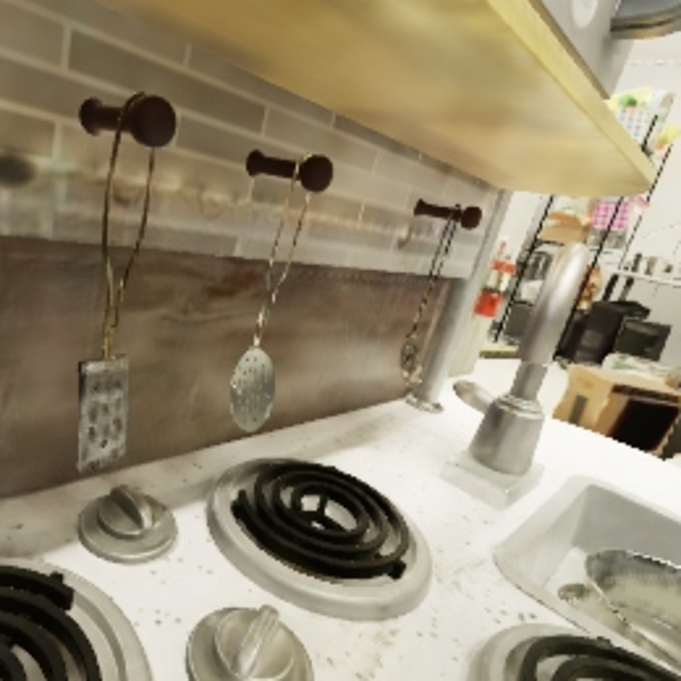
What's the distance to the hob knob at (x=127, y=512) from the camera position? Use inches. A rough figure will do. 9 inches
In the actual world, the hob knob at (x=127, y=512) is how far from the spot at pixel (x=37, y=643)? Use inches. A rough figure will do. 3 inches
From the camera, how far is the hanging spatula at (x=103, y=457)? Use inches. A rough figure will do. 8 inches
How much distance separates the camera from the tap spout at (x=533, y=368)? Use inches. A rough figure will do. 17 inches
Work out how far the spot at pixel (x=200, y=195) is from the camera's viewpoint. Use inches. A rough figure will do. 10 inches
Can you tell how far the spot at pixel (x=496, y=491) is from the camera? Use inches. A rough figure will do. 16 inches
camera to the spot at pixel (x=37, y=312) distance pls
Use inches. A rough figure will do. 8 inches
